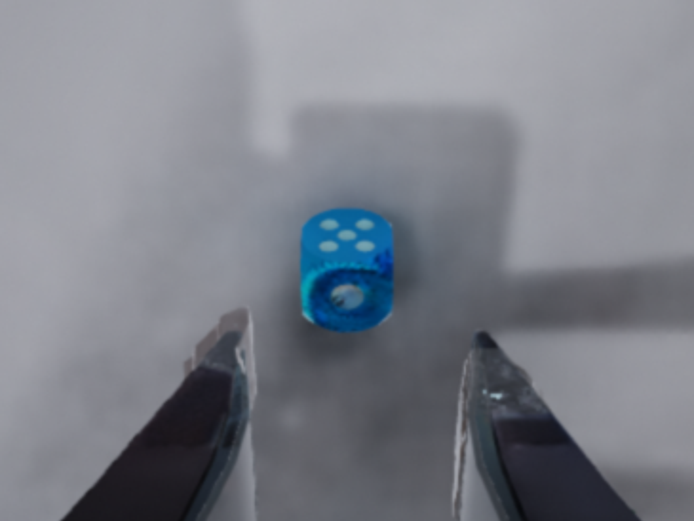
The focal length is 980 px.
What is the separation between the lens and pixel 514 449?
9.3 centimetres

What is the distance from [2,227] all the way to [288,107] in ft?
0.146

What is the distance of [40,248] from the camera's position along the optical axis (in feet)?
0.462

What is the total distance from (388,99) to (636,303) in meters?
0.051

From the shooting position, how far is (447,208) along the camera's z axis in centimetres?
13.6

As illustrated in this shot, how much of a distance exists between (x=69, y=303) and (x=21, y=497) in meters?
0.048

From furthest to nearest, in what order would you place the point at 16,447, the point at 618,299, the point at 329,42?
the point at 16,447
the point at 618,299
the point at 329,42

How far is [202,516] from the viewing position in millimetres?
86

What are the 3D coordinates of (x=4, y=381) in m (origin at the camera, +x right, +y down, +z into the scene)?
(-0.054, 0.019, 0.157)

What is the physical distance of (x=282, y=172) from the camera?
133mm

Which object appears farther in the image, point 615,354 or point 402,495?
point 402,495

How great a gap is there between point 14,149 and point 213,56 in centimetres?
3.0

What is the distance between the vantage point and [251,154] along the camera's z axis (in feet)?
0.430

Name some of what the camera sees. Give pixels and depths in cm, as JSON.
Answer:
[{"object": "blue die", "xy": [347, 269], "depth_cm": 12.7}]

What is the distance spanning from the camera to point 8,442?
0.166 metres

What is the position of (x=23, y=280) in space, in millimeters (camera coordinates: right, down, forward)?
(-47, 3, 144)

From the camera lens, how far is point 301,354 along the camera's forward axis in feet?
0.503
